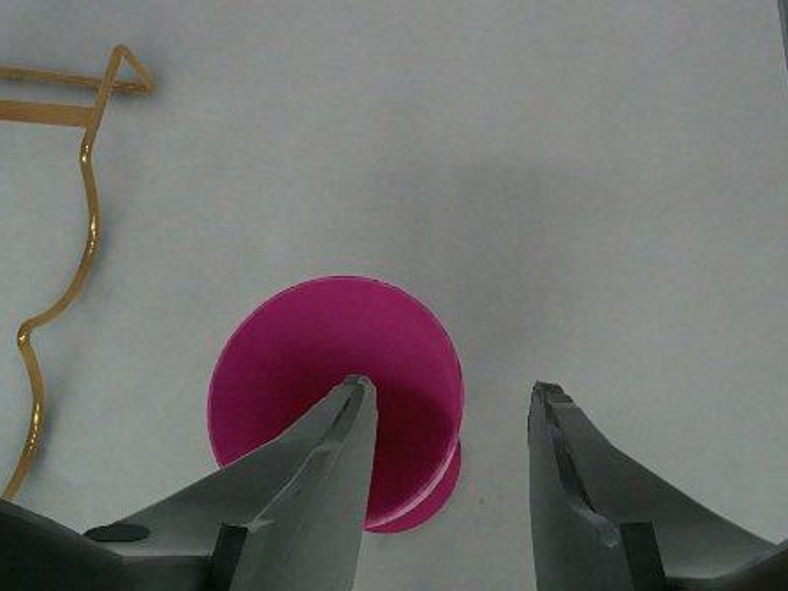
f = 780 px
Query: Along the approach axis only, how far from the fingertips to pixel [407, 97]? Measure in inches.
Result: About 12.9 inches.
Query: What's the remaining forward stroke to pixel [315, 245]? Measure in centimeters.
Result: About 23.5 centimeters.
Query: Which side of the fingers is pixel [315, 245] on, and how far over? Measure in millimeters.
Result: Left by 94 millimeters.
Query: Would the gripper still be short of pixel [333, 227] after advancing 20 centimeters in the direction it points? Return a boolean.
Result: True
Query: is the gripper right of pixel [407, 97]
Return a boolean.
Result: True
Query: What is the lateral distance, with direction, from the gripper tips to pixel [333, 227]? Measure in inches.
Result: Left by 3.3 inches.
